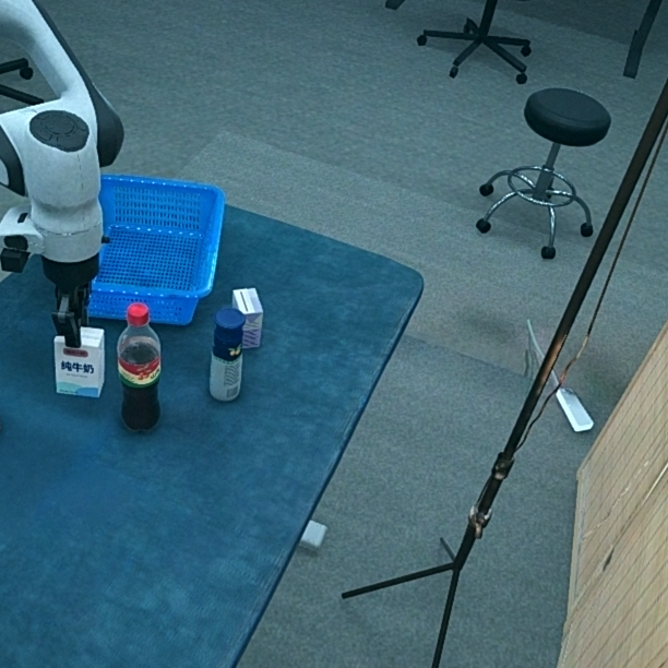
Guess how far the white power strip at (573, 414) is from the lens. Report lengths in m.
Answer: 2.58
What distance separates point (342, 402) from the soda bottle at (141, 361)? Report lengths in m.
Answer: 0.38
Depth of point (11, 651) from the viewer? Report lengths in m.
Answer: 1.05
